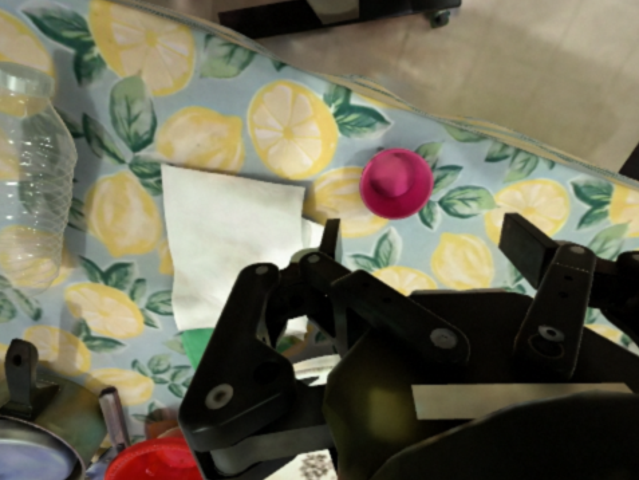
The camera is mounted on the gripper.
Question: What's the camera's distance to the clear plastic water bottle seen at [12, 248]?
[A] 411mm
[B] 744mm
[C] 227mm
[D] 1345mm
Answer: [C]

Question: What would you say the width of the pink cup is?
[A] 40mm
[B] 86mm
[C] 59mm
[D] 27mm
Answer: [C]

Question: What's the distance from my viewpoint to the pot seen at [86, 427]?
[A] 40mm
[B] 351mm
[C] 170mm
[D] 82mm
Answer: [B]

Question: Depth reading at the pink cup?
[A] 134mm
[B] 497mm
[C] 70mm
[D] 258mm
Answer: [D]

